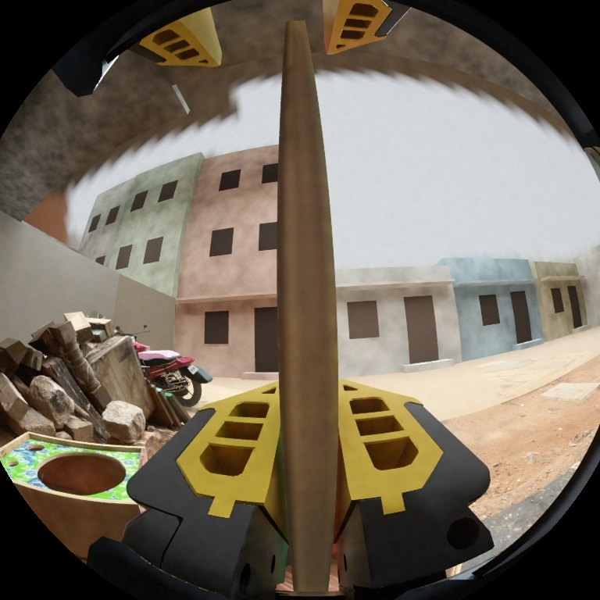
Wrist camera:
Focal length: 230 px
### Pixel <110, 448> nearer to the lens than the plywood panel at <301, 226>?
no

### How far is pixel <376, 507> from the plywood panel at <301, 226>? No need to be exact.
6 cm

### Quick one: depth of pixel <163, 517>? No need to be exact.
2 cm

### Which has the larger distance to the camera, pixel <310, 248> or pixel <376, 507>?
pixel <310, 248>

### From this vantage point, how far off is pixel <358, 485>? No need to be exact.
3 cm

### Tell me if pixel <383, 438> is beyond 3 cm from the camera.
yes

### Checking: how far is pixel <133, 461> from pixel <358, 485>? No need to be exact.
71 cm

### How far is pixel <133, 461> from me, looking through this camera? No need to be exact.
41 cm

